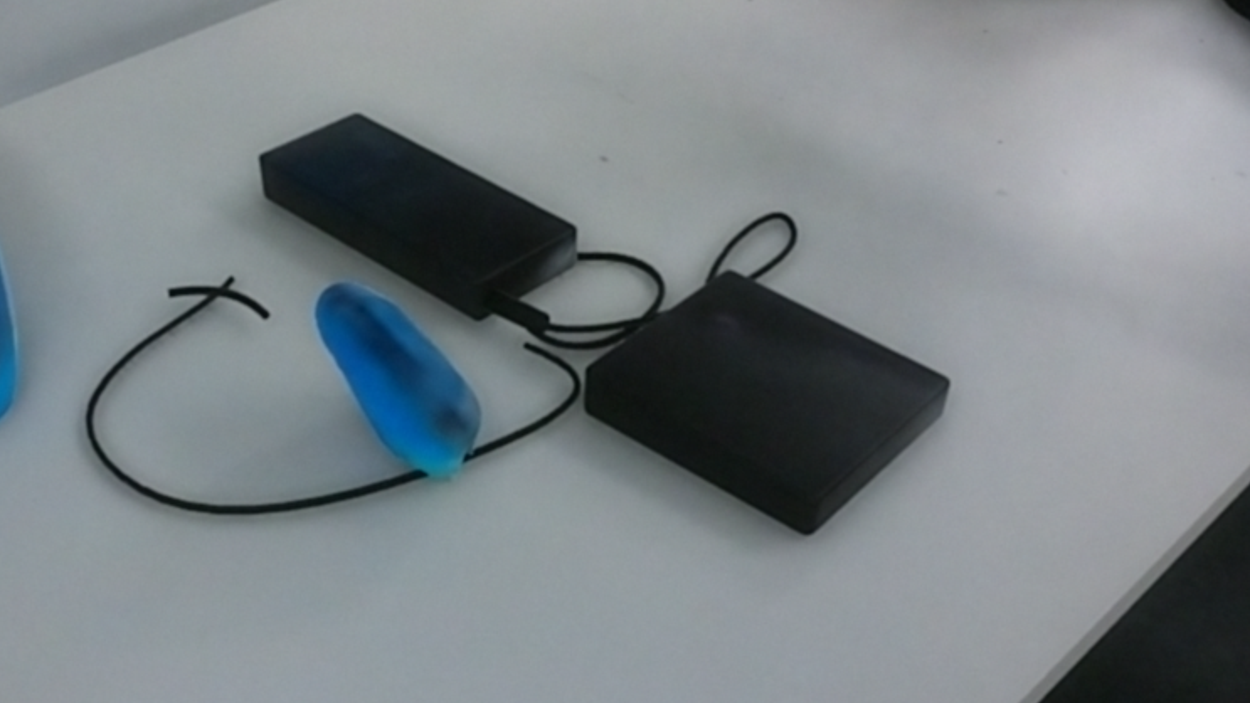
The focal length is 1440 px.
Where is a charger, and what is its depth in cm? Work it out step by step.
Pixel: (791, 446)
Edge pixels: (643, 326), (888, 464)
Span in the image = sqrt((888 - 643)**2 + (464 - 326)**2) = 281 px
Physical span ~ 14.9 cm
Distance from the camera = focal length * physical span / span in the image = 1440 * 14.9 / 281 = 76.4 cm
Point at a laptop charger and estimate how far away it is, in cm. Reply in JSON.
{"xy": [350, 185], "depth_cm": 90.0}
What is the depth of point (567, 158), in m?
0.98
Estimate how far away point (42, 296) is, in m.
0.87
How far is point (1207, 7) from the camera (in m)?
1.14
